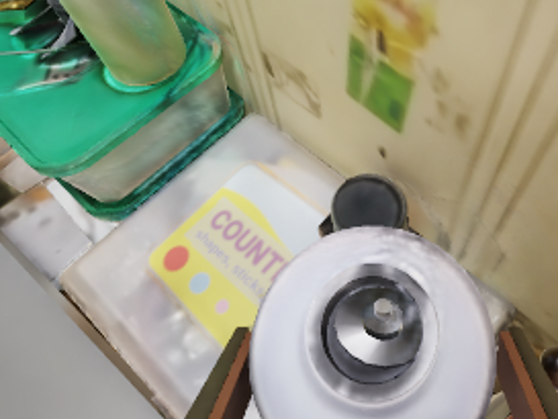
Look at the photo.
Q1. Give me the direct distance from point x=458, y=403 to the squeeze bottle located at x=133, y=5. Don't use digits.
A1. twenty-seven centimetres

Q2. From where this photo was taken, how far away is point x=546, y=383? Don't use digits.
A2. twelve centimetres

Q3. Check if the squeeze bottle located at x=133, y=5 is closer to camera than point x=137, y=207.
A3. yes

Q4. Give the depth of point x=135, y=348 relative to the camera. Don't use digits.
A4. thirty-four centimetres

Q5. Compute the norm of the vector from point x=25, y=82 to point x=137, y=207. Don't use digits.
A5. twelve centimetres

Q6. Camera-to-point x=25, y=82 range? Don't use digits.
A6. thirty-seven centimetres

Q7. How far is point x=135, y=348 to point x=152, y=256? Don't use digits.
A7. six centimetres

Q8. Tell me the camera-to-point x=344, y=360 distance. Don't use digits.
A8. thirteen centimetres

